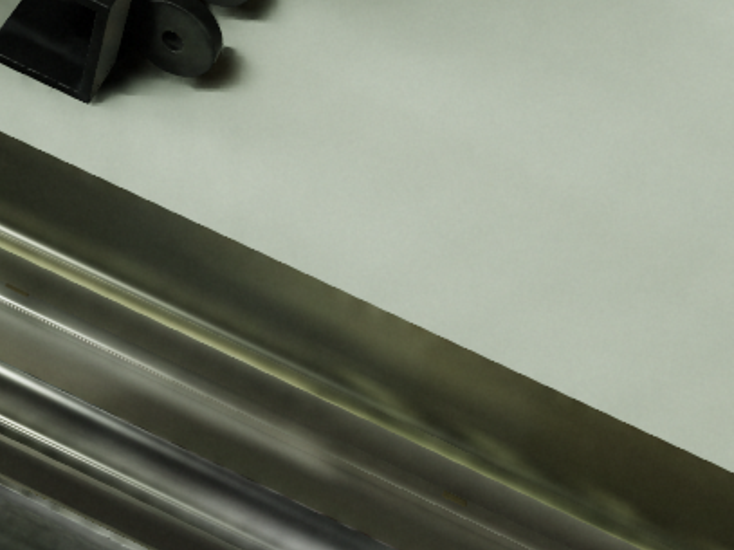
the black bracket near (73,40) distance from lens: 30.7 centimetres
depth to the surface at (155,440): 22.9 centimetres
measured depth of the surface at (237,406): 18.9 centimetres
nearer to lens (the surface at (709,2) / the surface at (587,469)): the surface at (587,469)
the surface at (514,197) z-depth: 33.4 centimetres
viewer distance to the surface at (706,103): 38.3 centimetres
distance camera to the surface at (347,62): 34.1 centimetres
